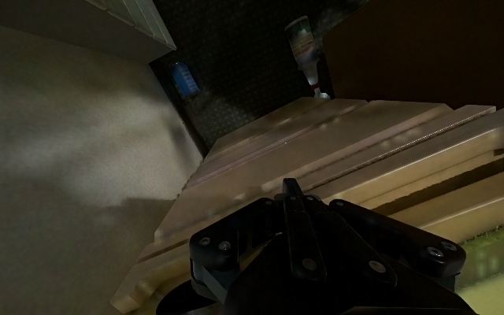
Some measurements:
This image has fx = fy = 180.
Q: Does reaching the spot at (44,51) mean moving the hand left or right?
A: Left.
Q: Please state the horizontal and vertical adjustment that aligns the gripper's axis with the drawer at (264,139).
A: 0.008 m left, 0.002 m up.
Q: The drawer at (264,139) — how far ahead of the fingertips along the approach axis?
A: 0.246 m.
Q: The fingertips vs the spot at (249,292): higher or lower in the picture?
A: Higher.
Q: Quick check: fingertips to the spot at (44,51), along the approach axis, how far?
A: 0.172 m.
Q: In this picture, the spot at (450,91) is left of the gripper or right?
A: Right.
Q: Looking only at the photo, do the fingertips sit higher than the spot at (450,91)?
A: No.
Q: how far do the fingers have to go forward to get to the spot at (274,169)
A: 0.078 m.
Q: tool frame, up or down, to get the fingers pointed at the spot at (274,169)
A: Down.
